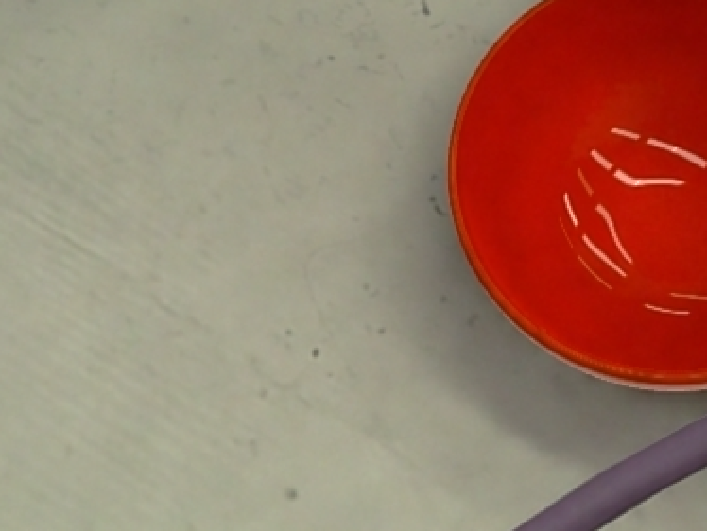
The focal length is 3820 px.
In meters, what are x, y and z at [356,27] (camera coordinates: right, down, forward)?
(0.001, -0.065, 1.036)

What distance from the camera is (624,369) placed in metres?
0.936

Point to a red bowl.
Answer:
[685, 284]

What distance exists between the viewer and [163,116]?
3.383 ft

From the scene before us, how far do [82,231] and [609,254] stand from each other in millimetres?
142

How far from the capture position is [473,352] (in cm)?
100.2

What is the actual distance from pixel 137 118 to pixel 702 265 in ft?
0.521

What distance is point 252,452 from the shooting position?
3.270 ft

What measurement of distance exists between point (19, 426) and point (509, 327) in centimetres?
13.1

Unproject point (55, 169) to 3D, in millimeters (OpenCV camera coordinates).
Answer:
(-80, -26, 1028)

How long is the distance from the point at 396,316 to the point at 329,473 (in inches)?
1.82

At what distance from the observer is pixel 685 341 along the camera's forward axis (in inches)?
38.57

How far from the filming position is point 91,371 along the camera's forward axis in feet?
3.305

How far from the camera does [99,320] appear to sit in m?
1.012

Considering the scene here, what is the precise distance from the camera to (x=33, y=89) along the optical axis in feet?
3.400
